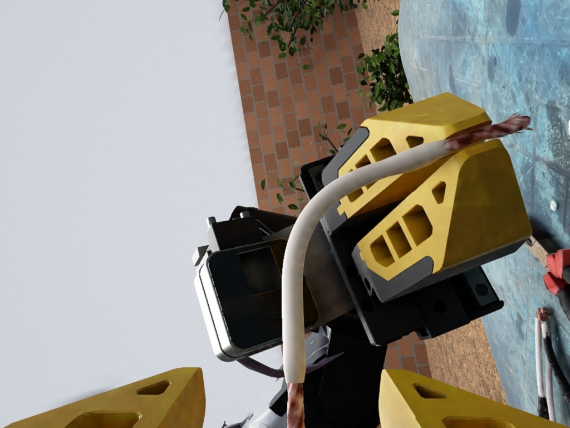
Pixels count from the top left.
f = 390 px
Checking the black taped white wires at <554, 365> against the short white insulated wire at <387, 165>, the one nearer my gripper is the short white insulated wire.
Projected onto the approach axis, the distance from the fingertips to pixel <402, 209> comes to 6cm.
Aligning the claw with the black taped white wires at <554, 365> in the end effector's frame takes 23cm right and 18cm down.
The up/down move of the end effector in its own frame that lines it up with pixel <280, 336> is 3cm down.
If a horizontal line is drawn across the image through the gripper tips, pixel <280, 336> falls above it.
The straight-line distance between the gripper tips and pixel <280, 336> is 6cm.
